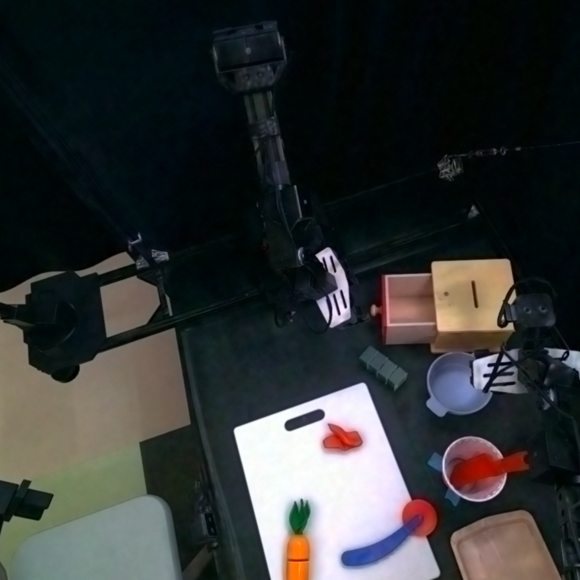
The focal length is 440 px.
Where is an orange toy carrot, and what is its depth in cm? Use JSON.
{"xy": [300, 549], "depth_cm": 73.1}
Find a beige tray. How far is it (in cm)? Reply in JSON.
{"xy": [515, 550], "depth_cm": 74.3}
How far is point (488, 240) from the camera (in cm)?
99.1
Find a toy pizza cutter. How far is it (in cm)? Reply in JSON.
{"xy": [413, 511], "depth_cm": 77.0}
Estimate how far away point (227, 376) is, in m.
0.912
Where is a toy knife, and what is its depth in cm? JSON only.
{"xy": [464, 476], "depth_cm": 76.4}
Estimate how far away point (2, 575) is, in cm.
97.0
